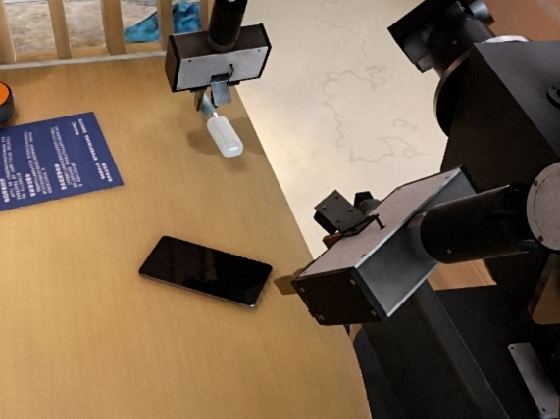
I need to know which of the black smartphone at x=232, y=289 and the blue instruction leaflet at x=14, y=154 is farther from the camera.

the blue instruction leaflet

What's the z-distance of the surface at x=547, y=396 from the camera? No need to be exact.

135 centimeters

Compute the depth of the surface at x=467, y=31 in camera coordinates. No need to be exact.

119 centimeters

